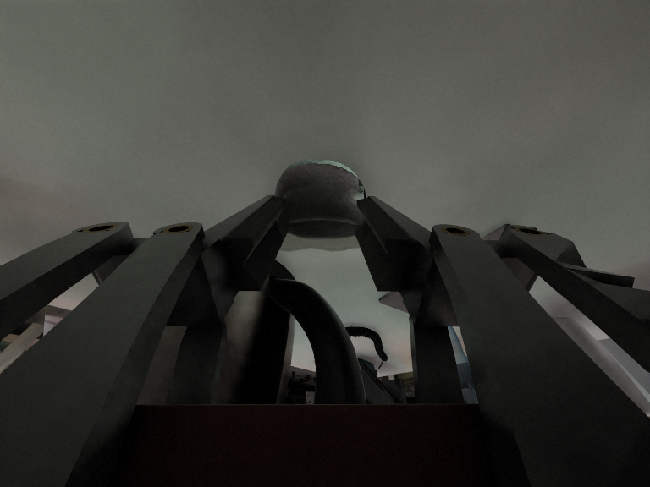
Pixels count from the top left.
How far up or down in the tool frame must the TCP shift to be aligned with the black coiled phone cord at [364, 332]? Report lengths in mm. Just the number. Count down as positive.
208
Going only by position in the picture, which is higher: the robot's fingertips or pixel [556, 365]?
the robot's fingertips
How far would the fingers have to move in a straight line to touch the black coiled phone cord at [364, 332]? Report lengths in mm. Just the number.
234
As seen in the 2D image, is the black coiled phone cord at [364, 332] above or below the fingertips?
below
